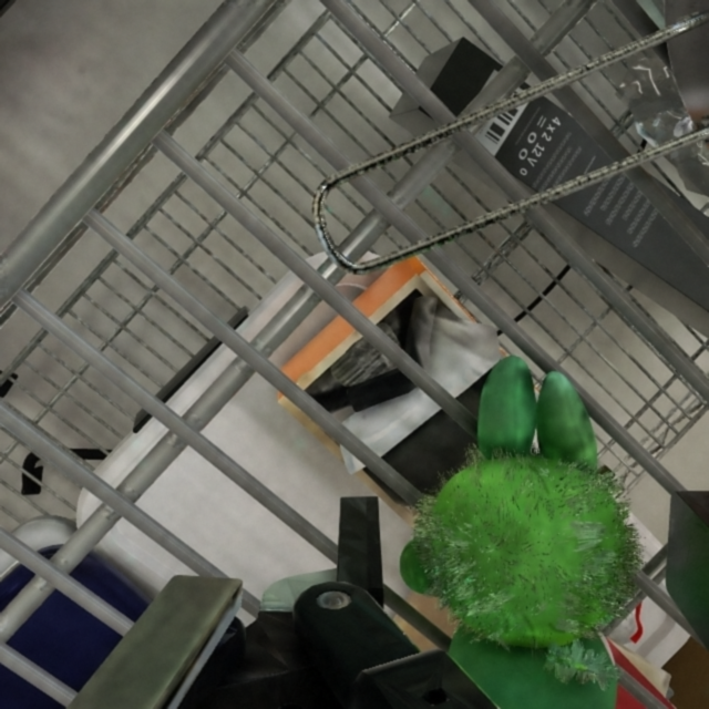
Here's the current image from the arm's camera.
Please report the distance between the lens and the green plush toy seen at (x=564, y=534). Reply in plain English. I'd estimate 15.3 cm.
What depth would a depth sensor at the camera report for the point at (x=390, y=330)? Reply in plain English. Somewhere near 53.0 cm.
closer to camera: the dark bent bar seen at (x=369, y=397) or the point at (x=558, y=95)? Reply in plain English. The point at (x=558, y=95), by the look of it.
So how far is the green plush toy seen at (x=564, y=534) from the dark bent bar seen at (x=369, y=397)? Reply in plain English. Straight line: 37.9 cm.
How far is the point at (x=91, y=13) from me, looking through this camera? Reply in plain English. Somewhere near 79.3 cm.
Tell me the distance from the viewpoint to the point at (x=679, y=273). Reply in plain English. The camera is 67.9 cm from the point at (x=679, y=273).
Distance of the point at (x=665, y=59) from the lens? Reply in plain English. It's roughly 16.5 cm from the lens.
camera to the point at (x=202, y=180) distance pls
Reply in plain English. Roughly 15.6 cm from the viewpoint.
